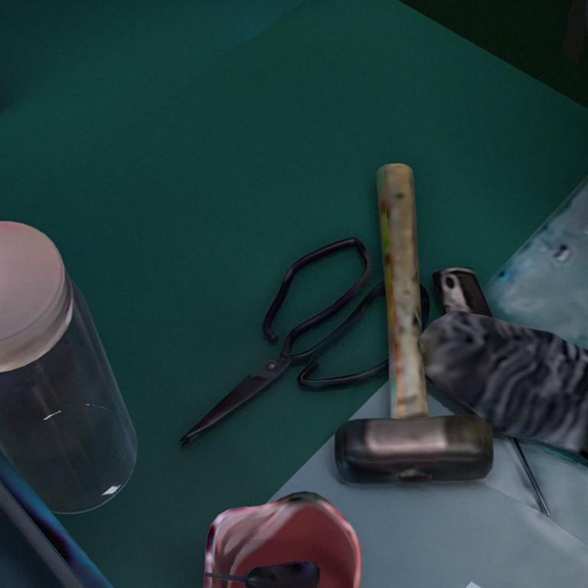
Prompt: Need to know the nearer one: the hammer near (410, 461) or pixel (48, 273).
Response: pixel (48, 273)

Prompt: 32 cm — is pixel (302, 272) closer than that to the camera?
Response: no

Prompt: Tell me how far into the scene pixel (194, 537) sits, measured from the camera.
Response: 53.8 cm

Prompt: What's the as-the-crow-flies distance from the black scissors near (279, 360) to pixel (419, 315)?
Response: 8.6 cm

